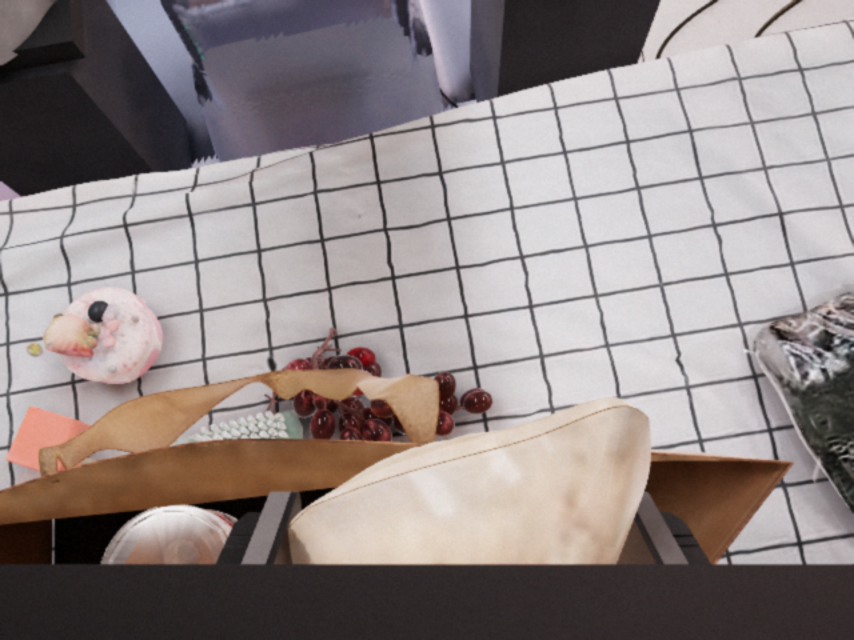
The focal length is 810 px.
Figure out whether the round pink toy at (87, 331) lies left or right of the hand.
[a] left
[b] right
[a] left
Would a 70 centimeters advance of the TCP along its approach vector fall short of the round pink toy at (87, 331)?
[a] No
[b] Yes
[a] No
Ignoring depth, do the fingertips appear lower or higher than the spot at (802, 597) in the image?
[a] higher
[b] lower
[a] higher
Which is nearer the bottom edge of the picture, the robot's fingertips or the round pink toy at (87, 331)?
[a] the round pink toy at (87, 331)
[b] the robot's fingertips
[b] the robot's fingertips
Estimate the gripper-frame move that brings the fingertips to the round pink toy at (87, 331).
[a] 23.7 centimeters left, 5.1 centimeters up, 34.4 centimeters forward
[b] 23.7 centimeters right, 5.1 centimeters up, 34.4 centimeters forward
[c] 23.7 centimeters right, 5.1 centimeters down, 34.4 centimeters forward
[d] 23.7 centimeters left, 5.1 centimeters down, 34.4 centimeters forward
[d] 23.7 centimeters left, 5.1 centimeters down, 34.4 centimeters forward
